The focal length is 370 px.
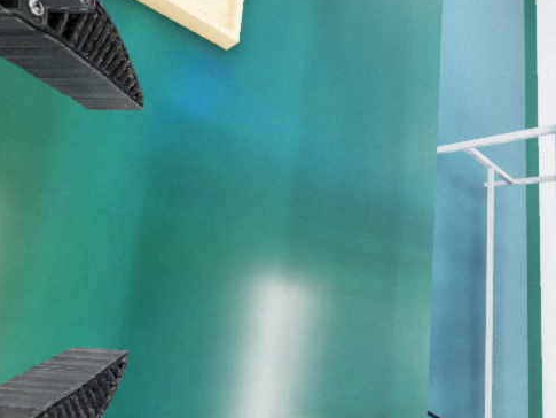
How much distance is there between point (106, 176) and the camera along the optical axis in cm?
36.0

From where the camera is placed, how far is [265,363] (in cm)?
47.1

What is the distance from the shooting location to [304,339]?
0.520 m

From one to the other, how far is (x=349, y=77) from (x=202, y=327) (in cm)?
46.6

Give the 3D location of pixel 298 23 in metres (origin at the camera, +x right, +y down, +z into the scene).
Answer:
(0.032, -0.276, 0.554)

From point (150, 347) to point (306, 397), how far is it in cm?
25.4

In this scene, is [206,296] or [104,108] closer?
[104,108]

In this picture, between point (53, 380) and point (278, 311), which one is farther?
point (278, 311)

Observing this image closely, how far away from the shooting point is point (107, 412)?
1.133 ft

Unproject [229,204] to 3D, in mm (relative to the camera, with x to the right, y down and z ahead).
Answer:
(-58, -5, 451)

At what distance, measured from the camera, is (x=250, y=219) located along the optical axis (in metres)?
0.470

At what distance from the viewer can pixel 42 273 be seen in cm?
32.0

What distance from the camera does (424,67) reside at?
821 mm

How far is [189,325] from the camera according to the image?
0.406 meters

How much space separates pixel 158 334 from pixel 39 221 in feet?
0.513

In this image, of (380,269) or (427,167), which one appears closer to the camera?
(380,269)

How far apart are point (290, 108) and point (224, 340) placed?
325mm
